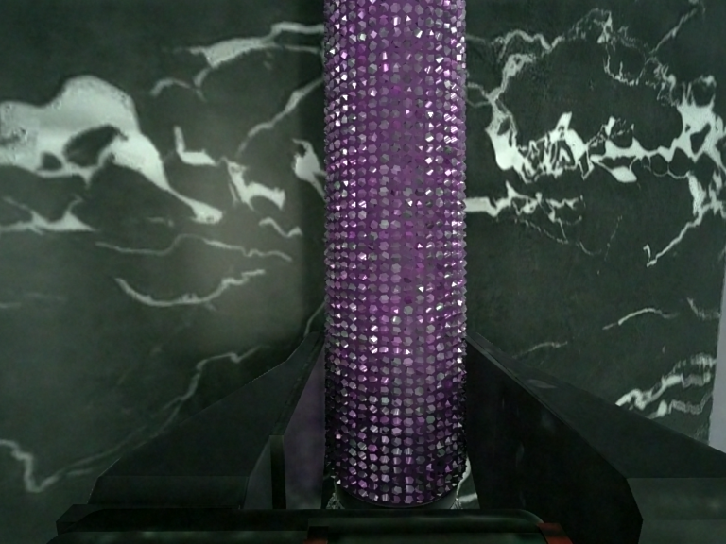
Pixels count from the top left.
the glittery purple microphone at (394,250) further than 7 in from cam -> no
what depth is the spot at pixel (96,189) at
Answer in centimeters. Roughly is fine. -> 11 cm
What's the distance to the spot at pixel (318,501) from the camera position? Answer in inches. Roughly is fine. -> 4 in
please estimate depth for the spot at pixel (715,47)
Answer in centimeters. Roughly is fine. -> 19 cm
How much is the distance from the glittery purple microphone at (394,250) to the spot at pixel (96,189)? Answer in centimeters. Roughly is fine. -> 8 cm
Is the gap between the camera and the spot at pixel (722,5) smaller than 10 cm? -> no
